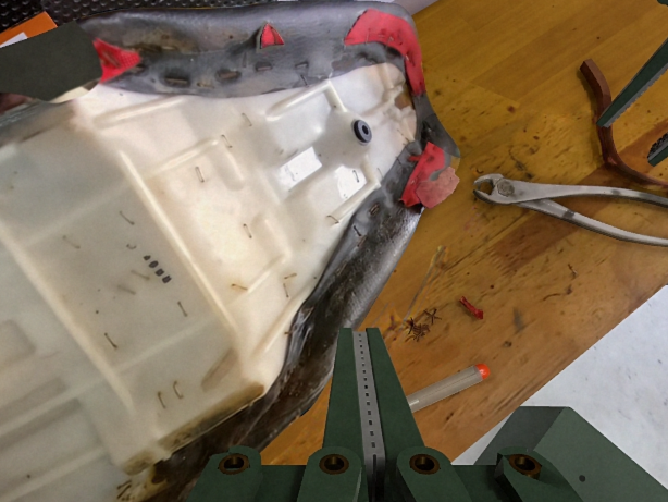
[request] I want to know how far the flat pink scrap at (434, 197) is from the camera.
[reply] about 36.4 cm
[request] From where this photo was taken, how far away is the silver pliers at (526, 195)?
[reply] about 41.5 cm
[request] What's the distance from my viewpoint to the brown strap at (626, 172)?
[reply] about 41.7 cm
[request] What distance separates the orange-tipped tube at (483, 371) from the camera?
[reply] about 36.8 cm
